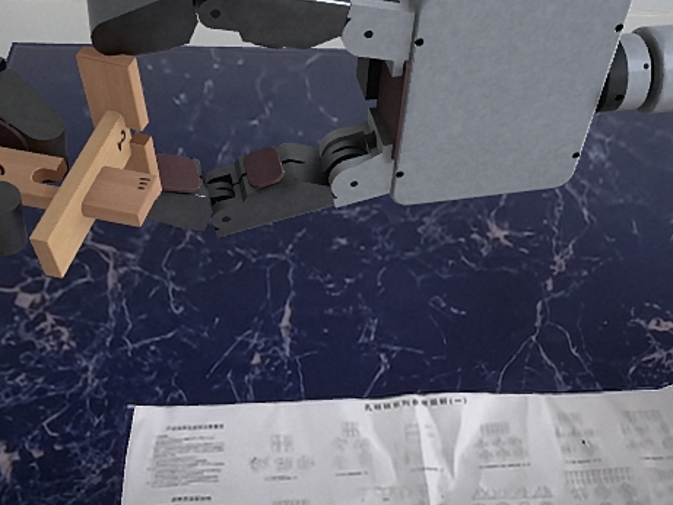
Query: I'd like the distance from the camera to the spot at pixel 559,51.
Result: Approximately 20.6 in
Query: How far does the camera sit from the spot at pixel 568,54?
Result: Approximately 20.7 in
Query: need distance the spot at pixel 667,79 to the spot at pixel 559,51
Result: Approximately 3.1 in
